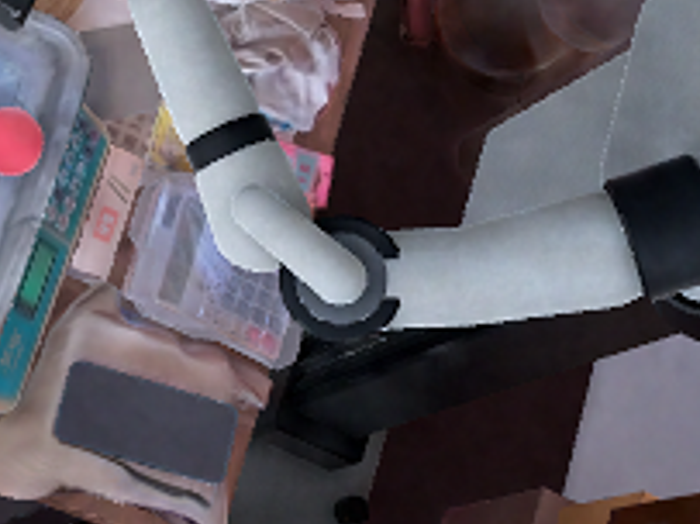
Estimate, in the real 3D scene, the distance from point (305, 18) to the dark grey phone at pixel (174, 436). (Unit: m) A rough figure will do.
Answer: 0.5
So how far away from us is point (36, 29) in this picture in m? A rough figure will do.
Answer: 1.5
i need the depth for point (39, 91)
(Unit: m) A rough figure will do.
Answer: 1.5
